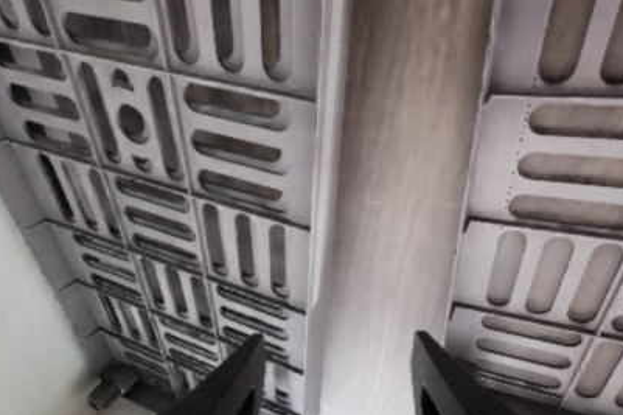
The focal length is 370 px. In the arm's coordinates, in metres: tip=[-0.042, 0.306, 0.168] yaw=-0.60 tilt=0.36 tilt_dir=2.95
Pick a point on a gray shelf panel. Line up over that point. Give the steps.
Gray shelf panel: pixel (56, 243)
Where the gripper would land: (407, 193)
Offset right in the image ≈ -0.232 m
Offset up in the image ≈ -0.068 m
Image right, in the arm's axes = (cos(yaw), sin(yaw)) = (cos(-0.60), sin(-0.60)) = (0.825, -0.565)
Image up, in the arm's axes = (-sin(yaw), cos(yaw)) = (0.565, 0.825)
Move = offset right × image right + offset up × image up = -0.232 × (0.825, -0.565) + (-0.068) × (0.565, 0.825) = (-0.230, 0.075) m
New position = tip + move = (-0.042, 0.306) + (-0.230, 0.075) = (-0.272, 0.381) m
Length of the move = √((-0.230)² + 0.075²) = 0.242 m
Lined up before the move (within 0.02 m)? 0.242 ≥ 0.02, so no
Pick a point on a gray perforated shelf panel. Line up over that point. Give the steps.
Gray perforated shelf panel: pixel (505, 95)
Where the gripper would land: (407, 193)
Offset right in the image ≈ 0.032 m
Offset up in the image ≈ 0.052 m
Image right, in the arm's axes = (cos(yaw), sin(yaw)) = (cos(-0.60), sin(-0.60)) = (0.825, -0.565)
Image up, in the arm's axes = (-sin(yaw), cos(yaw)) = (0.565, 0.825)
Move = offset right × image right + offset up × image up = 0.032 × (0.825, -0.565) + 0.052 × (0.565, 0.825) = (0.056, 0.025) m
New position = tip + move = (-0.042, 0.306) + (0.056, 0.025) = (0.014, 0.331) m
Length of the move = √(0.056² + 0.025²) = 0.061 m
Lined up before the move (within 0.02 m)? 0.061 ≥ 0.02, so no
